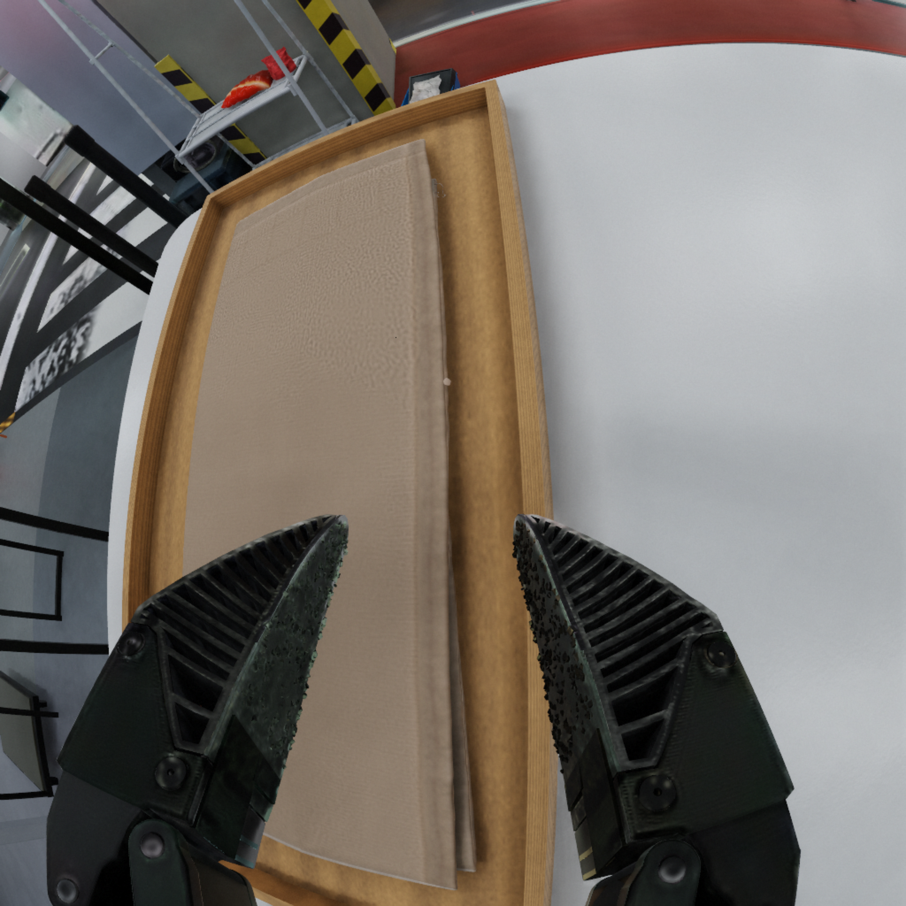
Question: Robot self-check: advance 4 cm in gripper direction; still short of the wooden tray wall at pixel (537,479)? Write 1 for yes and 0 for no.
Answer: 1

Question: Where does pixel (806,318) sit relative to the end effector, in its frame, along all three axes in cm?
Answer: right: 17.1; up: 4.5; forward: 8.6

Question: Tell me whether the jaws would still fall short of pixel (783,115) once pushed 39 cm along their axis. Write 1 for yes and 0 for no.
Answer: 0

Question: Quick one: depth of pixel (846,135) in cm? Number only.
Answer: 17.5

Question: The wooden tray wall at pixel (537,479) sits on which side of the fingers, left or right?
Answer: right

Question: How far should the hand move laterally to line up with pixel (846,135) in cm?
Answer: right: 26.2

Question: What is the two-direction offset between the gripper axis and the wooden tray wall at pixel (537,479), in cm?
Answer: right: 3.6; down: 2.0

